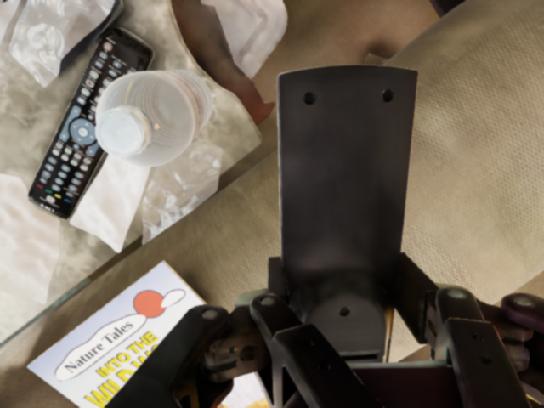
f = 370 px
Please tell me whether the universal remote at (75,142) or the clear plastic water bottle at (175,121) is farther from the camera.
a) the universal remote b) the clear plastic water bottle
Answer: a)
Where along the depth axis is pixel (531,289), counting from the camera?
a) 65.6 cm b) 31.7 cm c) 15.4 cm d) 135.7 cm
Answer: a)
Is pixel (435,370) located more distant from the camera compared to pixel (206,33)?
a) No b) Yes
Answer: a)
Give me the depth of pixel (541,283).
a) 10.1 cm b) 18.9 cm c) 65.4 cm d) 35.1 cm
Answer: c)
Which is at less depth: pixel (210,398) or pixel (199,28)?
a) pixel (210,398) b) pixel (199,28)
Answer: a)
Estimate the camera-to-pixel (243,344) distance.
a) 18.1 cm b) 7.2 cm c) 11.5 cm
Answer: c)
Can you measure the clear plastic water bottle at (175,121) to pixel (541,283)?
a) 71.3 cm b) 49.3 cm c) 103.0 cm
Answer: a)
